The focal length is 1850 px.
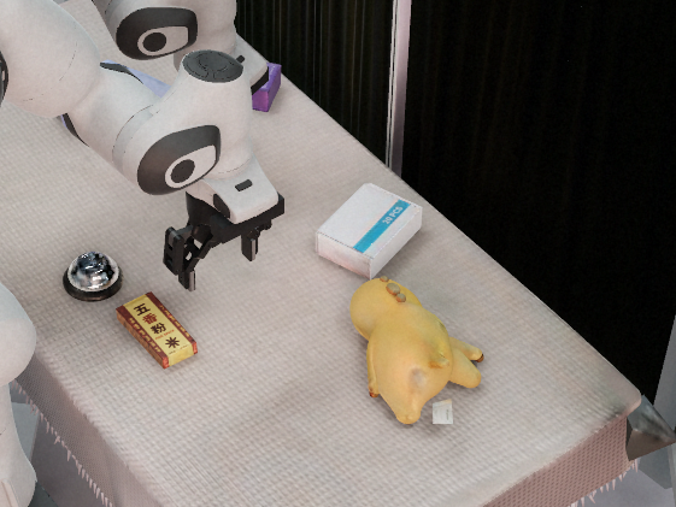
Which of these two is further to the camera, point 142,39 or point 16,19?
point 142,39

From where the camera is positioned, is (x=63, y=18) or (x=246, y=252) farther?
(x=246, y=252)

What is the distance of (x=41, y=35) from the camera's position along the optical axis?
181.1 cm

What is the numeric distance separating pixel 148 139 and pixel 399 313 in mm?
465

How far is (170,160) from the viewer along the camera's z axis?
2.05 meters

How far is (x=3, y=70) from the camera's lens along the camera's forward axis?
176.7 cm

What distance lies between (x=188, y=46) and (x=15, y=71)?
2.244ft

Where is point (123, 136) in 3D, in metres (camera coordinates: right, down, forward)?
(-0.241, -0.131, 2.067)

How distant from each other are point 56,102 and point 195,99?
0.23 m

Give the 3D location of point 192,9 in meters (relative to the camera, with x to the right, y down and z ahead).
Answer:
(-0.194, -0.325, 2.453)

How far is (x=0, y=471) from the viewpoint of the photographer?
214.0 centimetres

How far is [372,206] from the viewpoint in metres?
2.57

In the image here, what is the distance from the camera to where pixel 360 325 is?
2411 mm

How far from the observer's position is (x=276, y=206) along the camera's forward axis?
219.1cm

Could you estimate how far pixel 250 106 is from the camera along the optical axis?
6.960 feet

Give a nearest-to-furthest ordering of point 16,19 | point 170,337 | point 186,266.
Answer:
point 16,19 < point 186,266 < point 170,337

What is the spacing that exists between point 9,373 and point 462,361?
0.67 m
